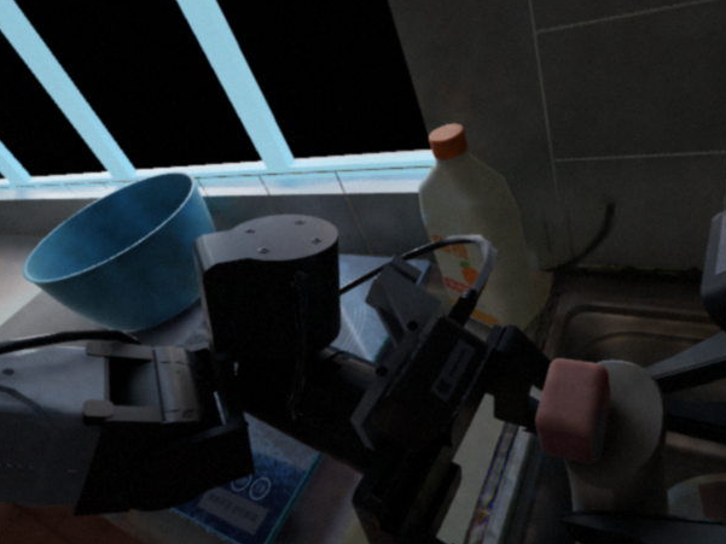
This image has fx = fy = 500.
nearer to lens (the blue container at (x=133, y=290) / point (x=63, y=401)): point (x=63, y=401)
distant one of point (x=602, y=503), point (x=435, y=305): point (x=435, y=305)
point (x=505, y=82) compared to point (x=627, y=409), nearer: point (x=627, y=409)
sensor-to-point (x=86, y=362) distance: 254 mm
point (x=249, y=206) depth from viewpoint: 832 mm
